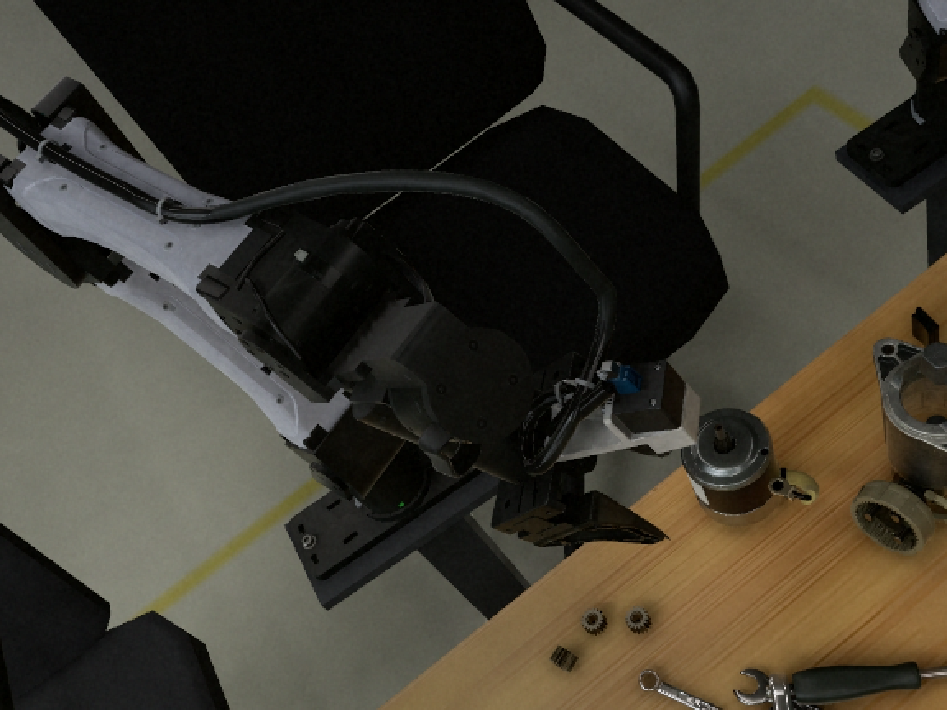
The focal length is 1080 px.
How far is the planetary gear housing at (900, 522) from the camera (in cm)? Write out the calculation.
Actual size ~ 5.9 cm
Edges: (858, 491), (927, 542)
Size in pixels = sqrt((927 - 858)**2 + (542 - 491)**2) = 86 px
Depth = focal length * actual size / size in pixels = 1080 * 5.9 / 86 = 74.1 cm
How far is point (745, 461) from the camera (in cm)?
79.3
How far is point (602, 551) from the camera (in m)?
0.880
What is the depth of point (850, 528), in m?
0.830
